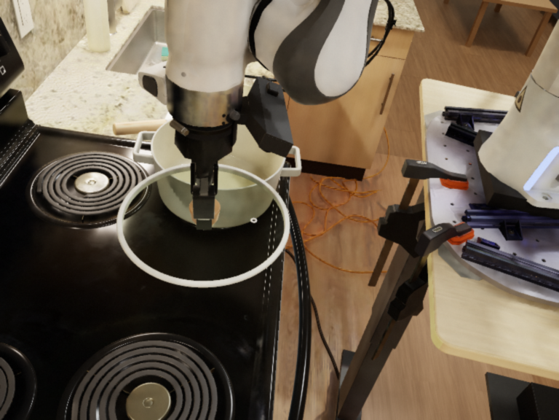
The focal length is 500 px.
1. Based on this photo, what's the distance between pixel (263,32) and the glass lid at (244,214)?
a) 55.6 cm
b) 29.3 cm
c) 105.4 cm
b)
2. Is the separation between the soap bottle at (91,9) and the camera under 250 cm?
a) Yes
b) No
a)
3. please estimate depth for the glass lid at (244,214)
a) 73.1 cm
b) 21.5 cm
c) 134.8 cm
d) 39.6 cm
a)
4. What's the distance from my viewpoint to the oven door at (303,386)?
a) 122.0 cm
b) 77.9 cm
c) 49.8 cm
b)
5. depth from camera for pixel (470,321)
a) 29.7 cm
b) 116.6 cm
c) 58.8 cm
c)
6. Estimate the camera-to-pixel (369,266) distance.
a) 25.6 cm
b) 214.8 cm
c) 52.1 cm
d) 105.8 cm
b)
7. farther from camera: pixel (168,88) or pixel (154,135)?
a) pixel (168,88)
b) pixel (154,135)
b)
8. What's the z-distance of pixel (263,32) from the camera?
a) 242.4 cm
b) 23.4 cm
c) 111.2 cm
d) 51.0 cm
d)
